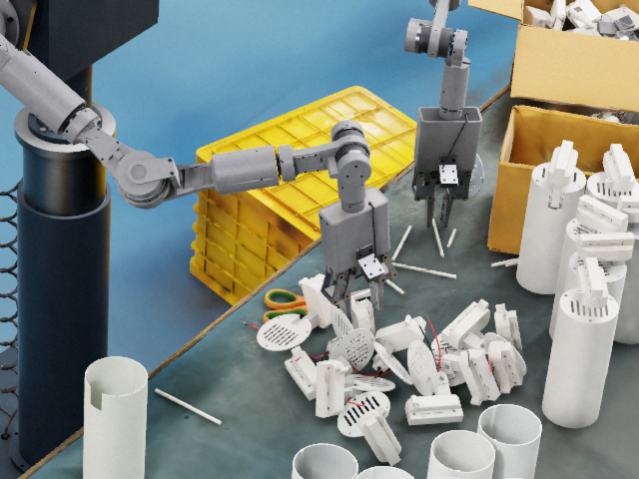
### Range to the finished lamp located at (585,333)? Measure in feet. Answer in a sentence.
The distance between the lens and the finished lamp located at (585,333) is 10.5 ft.

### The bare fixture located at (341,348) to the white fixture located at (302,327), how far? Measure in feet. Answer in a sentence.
The estimated distance from the white fixture located at (302,327) to the bare fixture located at (341,348) is 0.3 ft.

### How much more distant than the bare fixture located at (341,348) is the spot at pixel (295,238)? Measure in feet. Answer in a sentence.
Along the depth axis, the spot at pixel (295,238) lies beyond the bare fixture located at (341,348) by 4.1 ft.

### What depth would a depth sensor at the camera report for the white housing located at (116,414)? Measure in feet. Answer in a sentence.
The camera depth at the white housing located at (116,414) is 9.8 ft.

